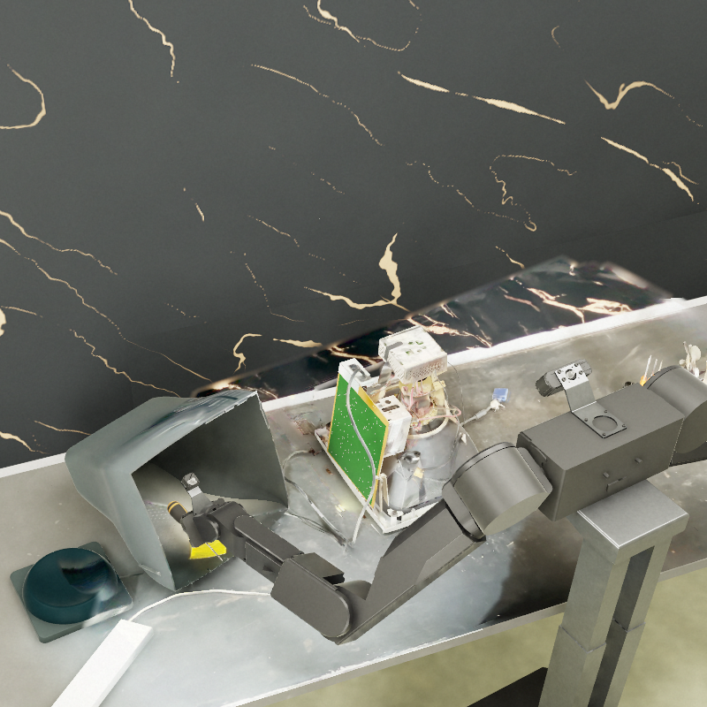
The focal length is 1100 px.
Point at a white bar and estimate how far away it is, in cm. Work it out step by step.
Pixel: (123, 638)
Edge pixels: (72, 679), (101, 702)
Span in the image = sqrt((101 - 72)**2 + (702 - 679)**2) = 37 px
True span ~ 7.1 cm
Depth = focal length * true span / span in the image = 1100 * 7.1 / 37 = 211.1 cm
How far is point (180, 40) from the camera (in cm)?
201.3
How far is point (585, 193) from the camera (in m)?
2.579
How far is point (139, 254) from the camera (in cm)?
227.1
